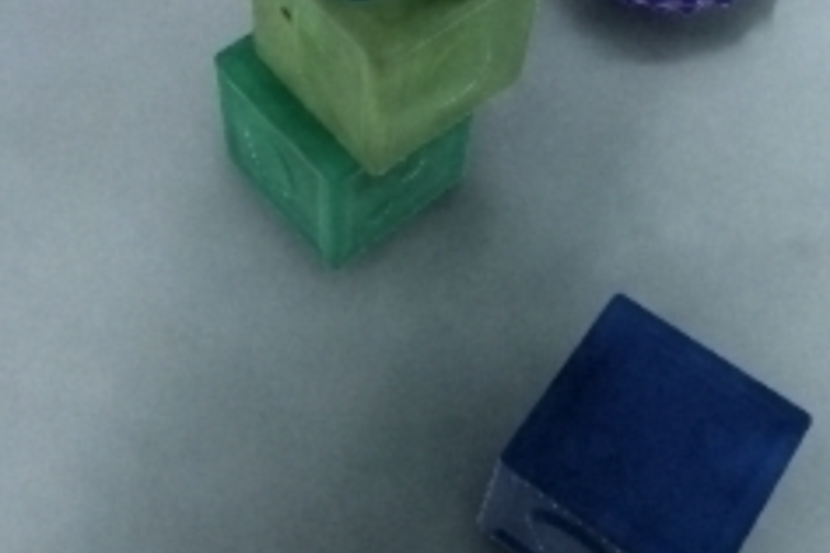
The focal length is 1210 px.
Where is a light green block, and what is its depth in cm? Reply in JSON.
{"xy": [362, 61], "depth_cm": 28.6}
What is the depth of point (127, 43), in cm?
40.9
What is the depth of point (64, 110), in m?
0.392
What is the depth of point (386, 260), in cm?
36.5
